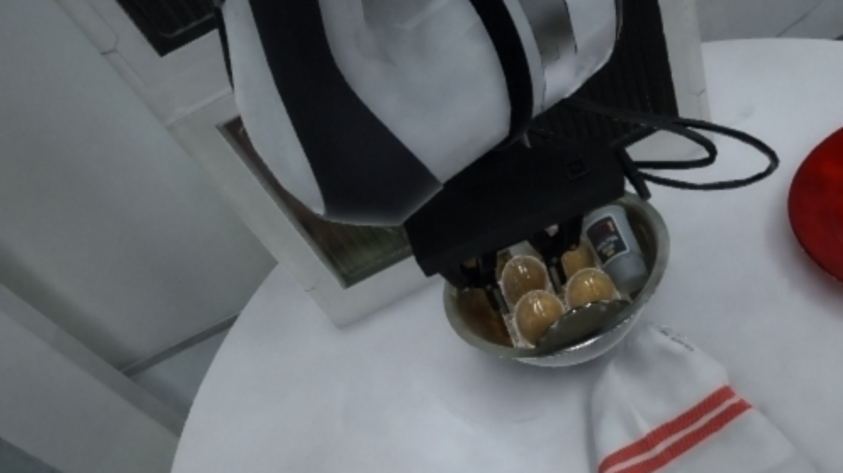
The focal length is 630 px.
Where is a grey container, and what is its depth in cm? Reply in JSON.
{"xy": [608, 246], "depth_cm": 53.1}
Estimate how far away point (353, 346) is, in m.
0.675
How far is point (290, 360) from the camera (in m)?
0.696
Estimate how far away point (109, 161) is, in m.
0.839
